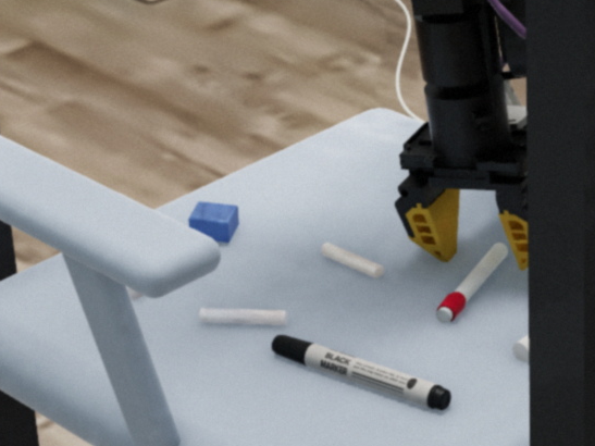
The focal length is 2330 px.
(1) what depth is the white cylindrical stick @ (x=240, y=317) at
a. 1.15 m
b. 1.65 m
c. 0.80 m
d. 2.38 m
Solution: b
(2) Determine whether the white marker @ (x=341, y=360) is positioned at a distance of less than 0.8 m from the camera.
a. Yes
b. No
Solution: b
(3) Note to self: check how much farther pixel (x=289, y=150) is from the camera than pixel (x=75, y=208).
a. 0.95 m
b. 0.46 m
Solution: b
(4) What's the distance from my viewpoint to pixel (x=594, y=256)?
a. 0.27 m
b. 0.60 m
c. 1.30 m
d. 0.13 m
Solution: c
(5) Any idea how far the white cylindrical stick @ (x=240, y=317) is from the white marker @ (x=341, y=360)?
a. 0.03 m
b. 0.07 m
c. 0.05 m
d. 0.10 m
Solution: d
